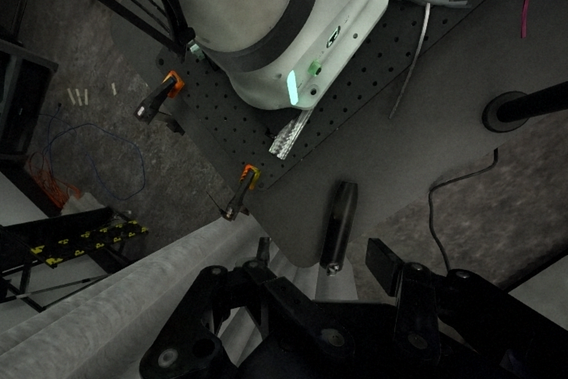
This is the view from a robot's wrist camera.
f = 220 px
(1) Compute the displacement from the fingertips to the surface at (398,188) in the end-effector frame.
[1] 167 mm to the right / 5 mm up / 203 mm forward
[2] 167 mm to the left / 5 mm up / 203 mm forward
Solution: [1]
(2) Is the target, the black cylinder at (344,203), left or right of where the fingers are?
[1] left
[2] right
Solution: [2]
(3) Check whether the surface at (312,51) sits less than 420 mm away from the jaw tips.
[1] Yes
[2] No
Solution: [1]
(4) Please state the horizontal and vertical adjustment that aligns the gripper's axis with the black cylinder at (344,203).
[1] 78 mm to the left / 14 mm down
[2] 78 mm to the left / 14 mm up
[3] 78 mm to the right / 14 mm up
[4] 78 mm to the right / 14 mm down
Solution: [4]
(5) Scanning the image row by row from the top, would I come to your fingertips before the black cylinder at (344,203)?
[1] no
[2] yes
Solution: [1]
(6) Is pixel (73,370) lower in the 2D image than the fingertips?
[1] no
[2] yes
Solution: [2]
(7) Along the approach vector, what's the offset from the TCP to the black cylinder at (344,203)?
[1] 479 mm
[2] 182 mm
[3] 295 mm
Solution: [2]
